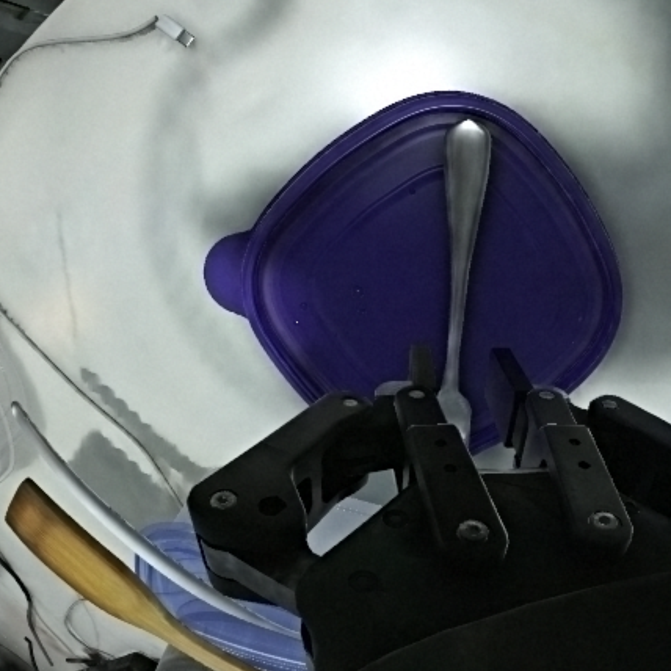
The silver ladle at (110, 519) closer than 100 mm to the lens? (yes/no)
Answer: No.
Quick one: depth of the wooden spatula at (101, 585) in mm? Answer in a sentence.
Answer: The camera is 202 mm from the wooden spatula at (101, 585).
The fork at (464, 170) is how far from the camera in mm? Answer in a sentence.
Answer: Its depth is about 180 mm.
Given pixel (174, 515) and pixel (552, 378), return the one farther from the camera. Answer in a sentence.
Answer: Pixel (174, 515) is the more distant one.
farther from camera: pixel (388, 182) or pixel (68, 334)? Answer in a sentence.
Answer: Pixel (68, 334) is the more distant one.
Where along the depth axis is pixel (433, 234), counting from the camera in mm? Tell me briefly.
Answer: Close to 198 mm.
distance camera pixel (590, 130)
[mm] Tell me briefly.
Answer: Depth: 171 mm.
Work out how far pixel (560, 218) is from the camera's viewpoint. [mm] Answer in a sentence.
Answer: It's 187 mm away.
